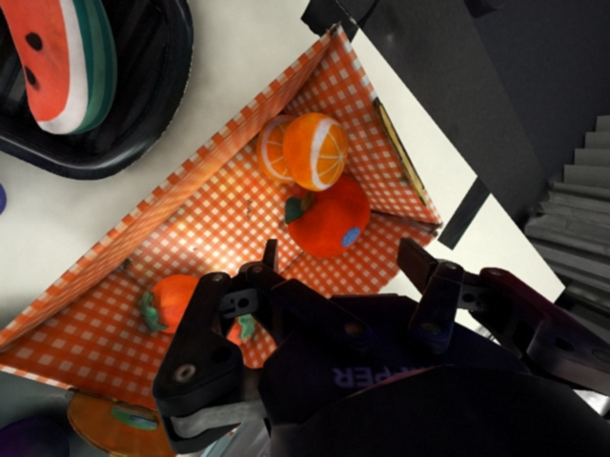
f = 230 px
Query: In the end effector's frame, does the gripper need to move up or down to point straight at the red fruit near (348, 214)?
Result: up
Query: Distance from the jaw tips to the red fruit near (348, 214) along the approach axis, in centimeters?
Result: 2.0 cm
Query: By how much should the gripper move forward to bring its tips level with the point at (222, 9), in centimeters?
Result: 8.0 cm
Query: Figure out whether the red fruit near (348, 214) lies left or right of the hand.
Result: right
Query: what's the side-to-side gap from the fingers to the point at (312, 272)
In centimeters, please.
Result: 1.3 cm to the left
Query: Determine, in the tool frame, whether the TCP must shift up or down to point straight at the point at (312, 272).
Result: down
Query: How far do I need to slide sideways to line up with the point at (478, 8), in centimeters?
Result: 15.9 cm to the right
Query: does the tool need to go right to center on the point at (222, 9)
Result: no
